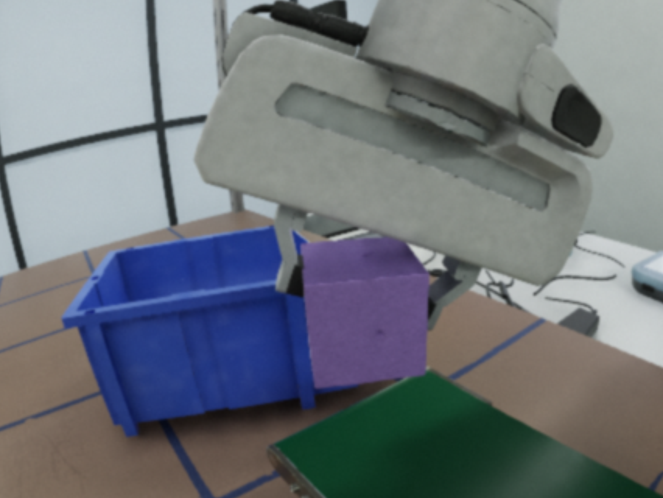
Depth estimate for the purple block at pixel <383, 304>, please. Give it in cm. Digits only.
22.0
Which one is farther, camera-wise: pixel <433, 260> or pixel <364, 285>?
pixel <433, 260>
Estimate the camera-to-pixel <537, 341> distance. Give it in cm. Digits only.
53.7
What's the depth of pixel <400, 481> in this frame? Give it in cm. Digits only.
26.7
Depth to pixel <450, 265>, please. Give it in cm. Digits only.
24.7
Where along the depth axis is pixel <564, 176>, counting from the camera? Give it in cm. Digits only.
21.3
